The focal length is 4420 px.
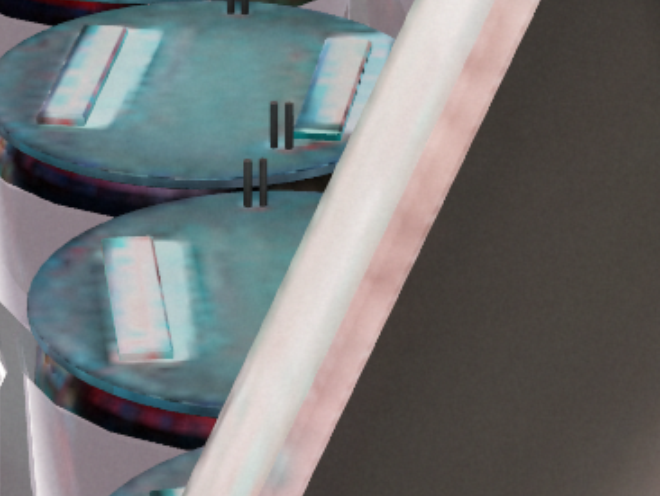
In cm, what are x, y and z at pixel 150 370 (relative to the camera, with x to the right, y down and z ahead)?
(-2.1, 1.5, 52.3)

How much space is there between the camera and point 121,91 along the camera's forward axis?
0.60 m

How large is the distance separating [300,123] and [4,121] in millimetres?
40

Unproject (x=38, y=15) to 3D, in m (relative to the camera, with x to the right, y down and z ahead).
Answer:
(-0.042, -0.034, 0.638)

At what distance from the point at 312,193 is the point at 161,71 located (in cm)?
4.5

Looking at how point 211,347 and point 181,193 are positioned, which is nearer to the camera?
point 211,347

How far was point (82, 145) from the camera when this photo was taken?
0.58 m

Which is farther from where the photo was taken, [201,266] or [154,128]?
[154,128]

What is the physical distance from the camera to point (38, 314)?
537mm

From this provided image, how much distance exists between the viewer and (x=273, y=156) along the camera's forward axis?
57.9 cm

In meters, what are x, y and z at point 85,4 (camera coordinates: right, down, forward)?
(-0.035, -0.035, 0.636)

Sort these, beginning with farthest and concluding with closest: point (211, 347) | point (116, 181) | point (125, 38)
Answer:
1. point (125, 38)
2. point (116, 181)
3. point (211, 347)

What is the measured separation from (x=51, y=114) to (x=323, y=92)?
0.04m

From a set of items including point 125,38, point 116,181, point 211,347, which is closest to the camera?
point 211,347

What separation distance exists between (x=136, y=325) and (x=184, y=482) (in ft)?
0.12

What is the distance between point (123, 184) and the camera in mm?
579

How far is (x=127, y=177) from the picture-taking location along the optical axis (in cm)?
57.4

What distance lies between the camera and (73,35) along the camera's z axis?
0.62 m

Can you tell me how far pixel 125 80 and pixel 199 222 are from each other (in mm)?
47

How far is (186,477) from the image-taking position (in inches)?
19.67

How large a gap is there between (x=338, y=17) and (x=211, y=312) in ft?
0.31

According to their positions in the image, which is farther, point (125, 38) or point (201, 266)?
point (125, 38)

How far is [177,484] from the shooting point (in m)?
0.50
